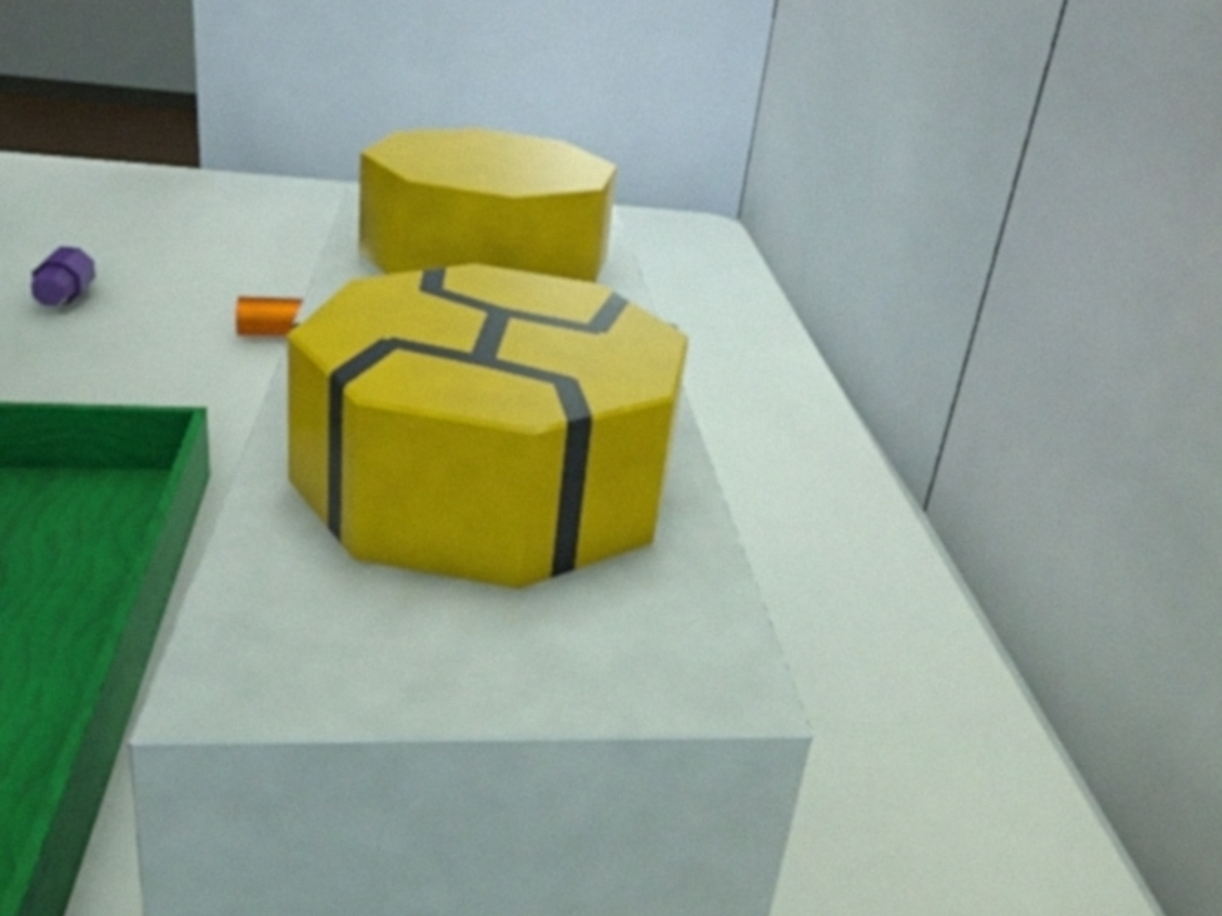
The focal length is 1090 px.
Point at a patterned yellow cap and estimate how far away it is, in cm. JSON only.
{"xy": [456, 379], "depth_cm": 10.0}
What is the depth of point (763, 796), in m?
0.090
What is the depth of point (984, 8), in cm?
46.0
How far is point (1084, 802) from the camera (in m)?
0.344
